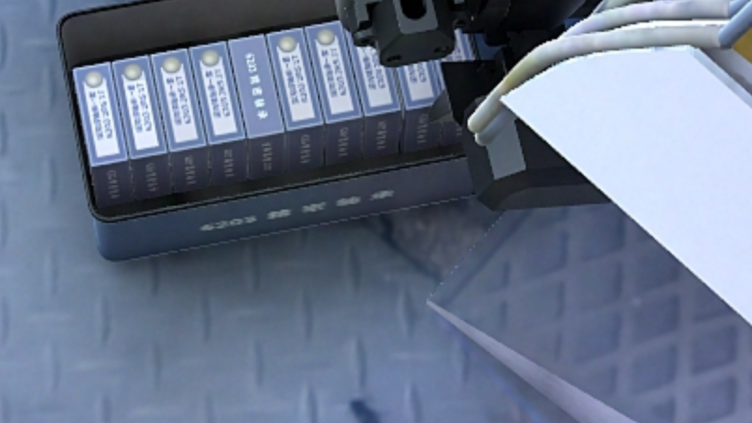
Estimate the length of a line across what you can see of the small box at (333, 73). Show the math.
True size ≈ 6.2 cm
Edges: (326, 22), (346, 160)
Size in the image = sqrt((346 - 326)^2 + (160 - 22)^2) = 139 px
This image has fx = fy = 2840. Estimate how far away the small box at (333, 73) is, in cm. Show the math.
Distance from the camera = focal length * true size / size in the image = 2840 * 6.2 / 139 = 126.7 cm
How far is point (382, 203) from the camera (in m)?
1.194
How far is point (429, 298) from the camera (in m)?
1.184
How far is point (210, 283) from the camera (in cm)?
119.2
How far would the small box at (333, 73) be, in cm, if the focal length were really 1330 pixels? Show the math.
Distance from the camera = focal length * true size / size in the image = 1330 * 6.2 / 139 = 59.3 cm
